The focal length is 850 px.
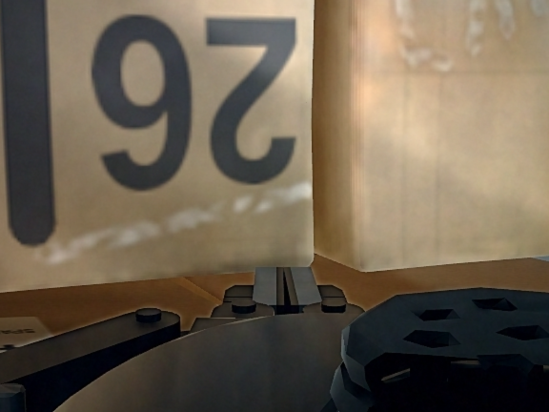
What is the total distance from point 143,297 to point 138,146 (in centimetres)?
11.2

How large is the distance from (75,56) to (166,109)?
0.024 metres

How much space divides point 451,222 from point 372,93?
43 mm

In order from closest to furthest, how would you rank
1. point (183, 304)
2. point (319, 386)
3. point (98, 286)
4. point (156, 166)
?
1. point (319, 386)
2. point (156, 166)
3. point (183, 304)
4. point (98, 286)

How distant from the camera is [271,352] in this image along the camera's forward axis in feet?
0.220

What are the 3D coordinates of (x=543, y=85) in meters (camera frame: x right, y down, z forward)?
(0.074, -0.033, 0.237)

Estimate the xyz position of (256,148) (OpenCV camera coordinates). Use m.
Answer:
(-0.004, -0.015, 0.214)

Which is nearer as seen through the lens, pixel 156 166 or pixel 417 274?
pixel 156 166

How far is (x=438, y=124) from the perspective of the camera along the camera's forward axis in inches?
8.94

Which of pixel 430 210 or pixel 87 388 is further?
pixel 430 210

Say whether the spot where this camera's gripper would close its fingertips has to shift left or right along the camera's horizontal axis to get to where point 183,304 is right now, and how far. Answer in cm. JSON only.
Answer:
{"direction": "left", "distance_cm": 3.3}

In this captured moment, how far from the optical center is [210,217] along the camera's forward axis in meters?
0.211

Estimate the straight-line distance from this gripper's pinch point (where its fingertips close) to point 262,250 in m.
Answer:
0.020

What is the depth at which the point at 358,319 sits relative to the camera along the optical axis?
0.065 feet

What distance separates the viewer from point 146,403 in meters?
0.063

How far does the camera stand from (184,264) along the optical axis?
210 millimetres

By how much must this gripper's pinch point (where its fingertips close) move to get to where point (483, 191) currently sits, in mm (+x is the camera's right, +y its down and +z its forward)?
(56, -30, 30)

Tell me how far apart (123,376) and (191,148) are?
0.137 m

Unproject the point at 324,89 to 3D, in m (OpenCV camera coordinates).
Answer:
(0.014, -0.032, 0.234)

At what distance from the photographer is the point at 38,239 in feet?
0.637

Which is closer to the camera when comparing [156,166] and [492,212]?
[156,166]

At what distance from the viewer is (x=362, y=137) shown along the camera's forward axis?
0.719ft

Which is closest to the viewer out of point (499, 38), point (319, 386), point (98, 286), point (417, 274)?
point (319, 386)

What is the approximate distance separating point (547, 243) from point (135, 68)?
12.7cm

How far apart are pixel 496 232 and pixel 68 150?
0.119 meters

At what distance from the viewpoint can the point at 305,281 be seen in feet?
0.632

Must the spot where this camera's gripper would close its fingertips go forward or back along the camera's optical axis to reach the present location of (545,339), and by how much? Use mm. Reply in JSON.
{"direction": "back", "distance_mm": 187}
